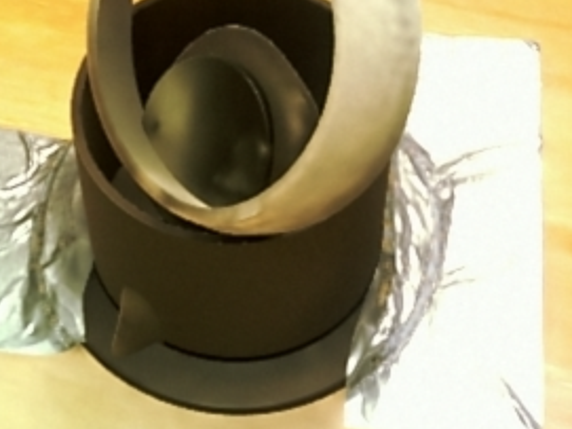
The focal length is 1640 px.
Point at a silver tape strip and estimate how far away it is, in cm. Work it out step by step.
Pixel: (486, 273)
Edges: (384, 235), (544, 243)
Apparent size = sqrt((544 - 384)**2 + (243 - 235)**2) = 160 px
Physical size ~ 4.4 cm
Depth = focal length * physical size / apparent size = 1640 * 4.4 / 160 = 45.1 cm
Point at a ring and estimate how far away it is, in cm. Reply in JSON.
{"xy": [248, 134], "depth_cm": 37.6}
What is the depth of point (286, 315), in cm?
41.0
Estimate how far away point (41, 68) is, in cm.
49.5
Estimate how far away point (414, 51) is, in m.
0.34
